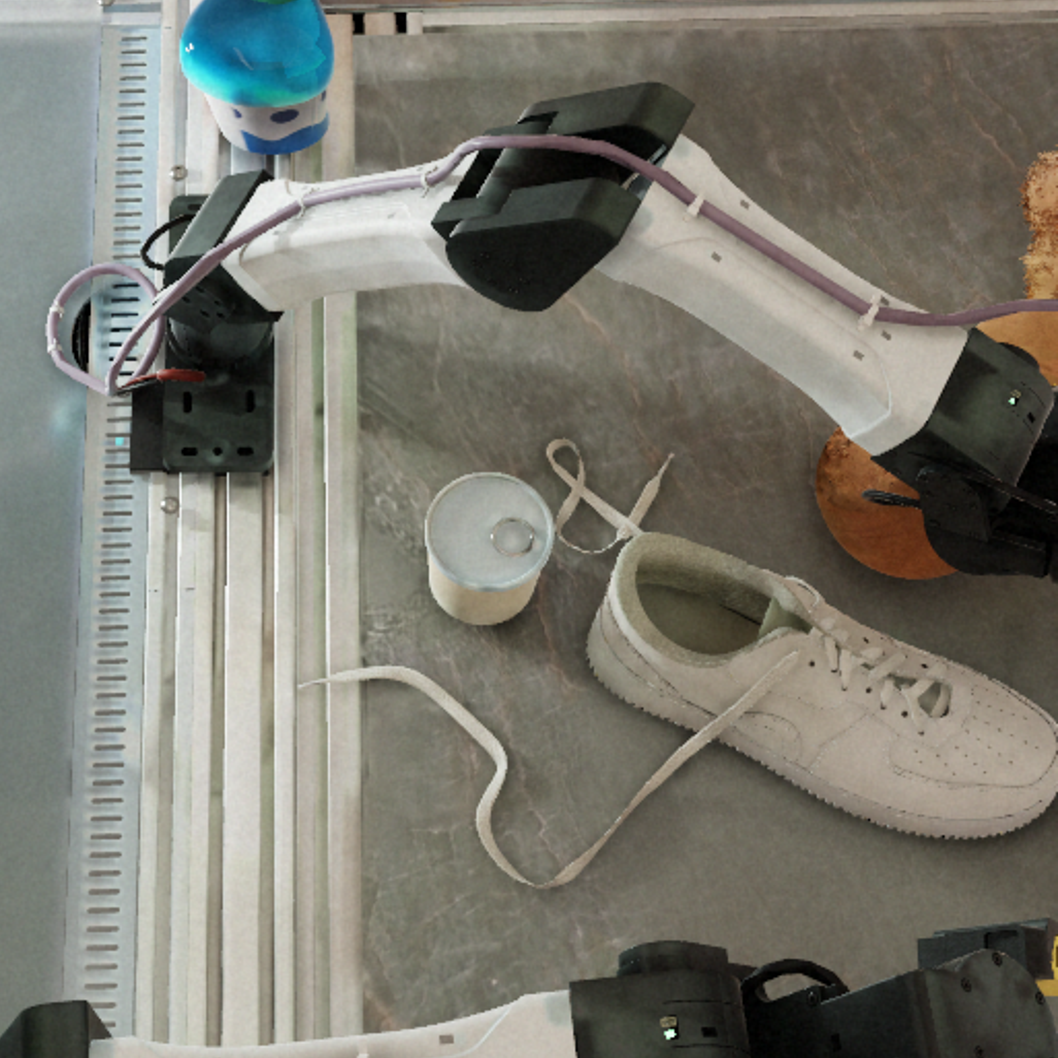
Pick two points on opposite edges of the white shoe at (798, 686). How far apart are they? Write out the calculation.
True size: about 27.8 cm
Edges: (606, 594), (1046, 806)
Size in pixels = sqrt((1046 - 606)^2 + (806 - 594)^2) = 488 px
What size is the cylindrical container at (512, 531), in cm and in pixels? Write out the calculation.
True size: about 9.4 cm
Edges: (489, 472), (489, 624)
Size in pixels = 624 - 472 = 152 px
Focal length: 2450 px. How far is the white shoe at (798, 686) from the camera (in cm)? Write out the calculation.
Depth = focal length * true size / size in pixels = 2450 * 27.8 / 488 = 139.6 cm
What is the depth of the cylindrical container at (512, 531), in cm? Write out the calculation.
Depth = focal length * true size / size in pixels = 2450 * 9.4 / 152 = 151.5 cm
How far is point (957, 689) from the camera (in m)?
1.38
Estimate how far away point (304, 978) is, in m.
1.41
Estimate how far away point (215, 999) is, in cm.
138.8
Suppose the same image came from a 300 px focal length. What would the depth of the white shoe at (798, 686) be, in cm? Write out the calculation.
Depth = focal length * true size / size in pixels = 300 * 27.8 / 488 = 17.1 cm
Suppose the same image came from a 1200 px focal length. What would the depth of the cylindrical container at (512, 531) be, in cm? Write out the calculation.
Depth = focal length * true size / size in pixels = 1200 * 9.4 / 152 = 74.2 cm
